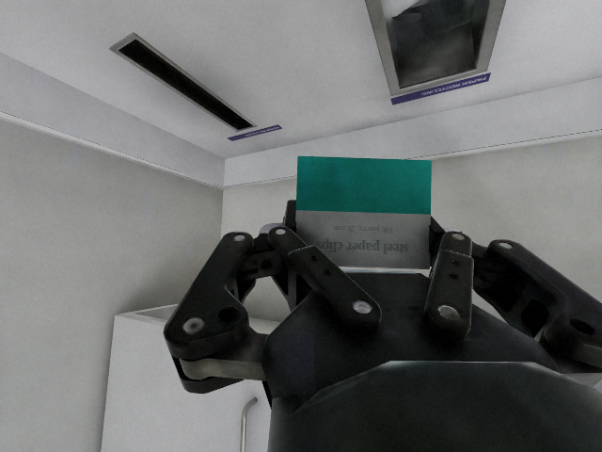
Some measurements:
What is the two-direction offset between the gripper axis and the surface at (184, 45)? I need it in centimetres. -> Jog 23 cm left and 12 cm up.
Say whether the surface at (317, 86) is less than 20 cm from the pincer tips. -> No.
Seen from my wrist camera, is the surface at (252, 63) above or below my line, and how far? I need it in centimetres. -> Approximately 10 cm up.
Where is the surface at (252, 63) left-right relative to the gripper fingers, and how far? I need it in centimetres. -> I'd say 13 cm left.
